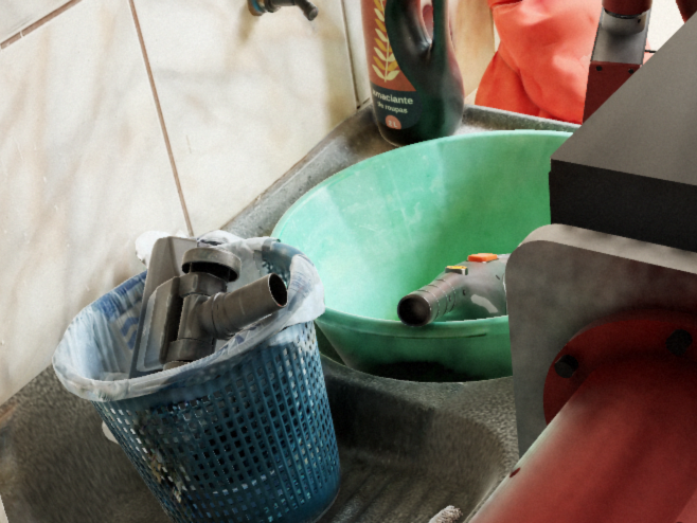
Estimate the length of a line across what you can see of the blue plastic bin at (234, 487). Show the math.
Actual size ≈ 22.1 cm
Edges: (134, 466), (313, 326)
Size in the image = sqrt((313 - 134)^2 + (466 - 326)^2) = 227 px
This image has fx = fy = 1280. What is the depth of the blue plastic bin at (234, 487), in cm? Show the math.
Distance from the camera = focal length * actual size / size in the image = 1280 * 22.1 / 227 = 124.6 cm
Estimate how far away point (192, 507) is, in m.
1.250
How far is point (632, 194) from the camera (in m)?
0.598
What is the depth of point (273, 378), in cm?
118.4
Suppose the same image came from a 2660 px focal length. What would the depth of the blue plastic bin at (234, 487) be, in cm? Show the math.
Distance from the camera = focal length * actual size / size in the image = 2660 * 22.1 / 227 = 259.0 cm
